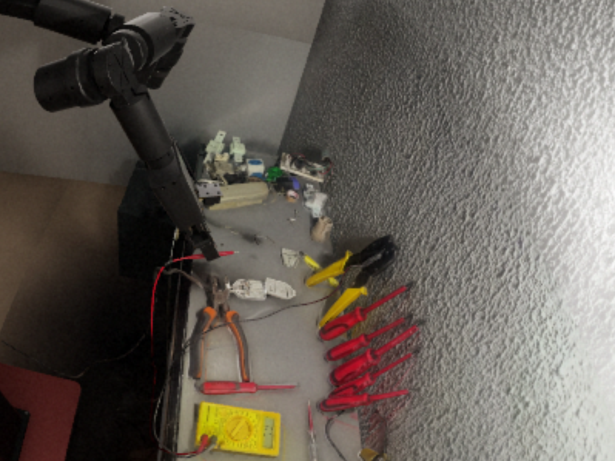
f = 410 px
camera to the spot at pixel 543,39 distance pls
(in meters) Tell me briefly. 0.402 meters or so.
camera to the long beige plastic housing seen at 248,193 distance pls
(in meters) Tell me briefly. 0.876 meters or so.
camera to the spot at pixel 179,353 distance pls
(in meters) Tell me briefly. 0.626 meters or so.
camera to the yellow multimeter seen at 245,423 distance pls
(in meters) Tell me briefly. 0.561 meters or so.
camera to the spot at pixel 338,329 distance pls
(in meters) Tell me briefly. 0.699 meters or so.
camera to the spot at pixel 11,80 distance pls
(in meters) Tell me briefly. 1.266 meters or so.
